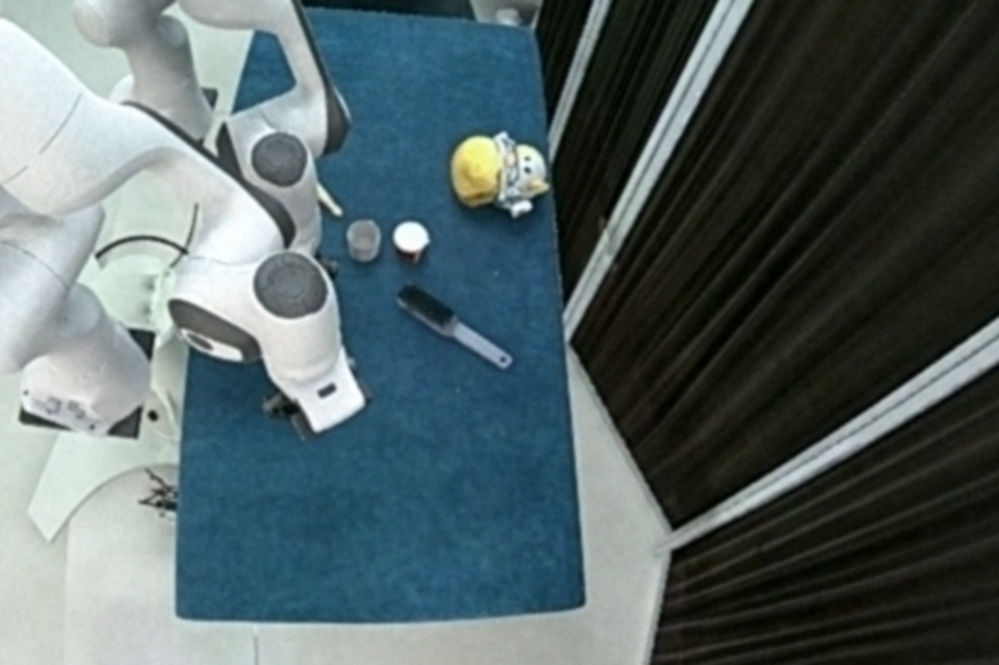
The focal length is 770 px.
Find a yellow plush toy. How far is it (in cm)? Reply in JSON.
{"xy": [510, 184], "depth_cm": 126.8}
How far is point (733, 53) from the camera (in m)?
1.11
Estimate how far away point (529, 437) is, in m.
1.16
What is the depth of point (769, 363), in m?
1.27
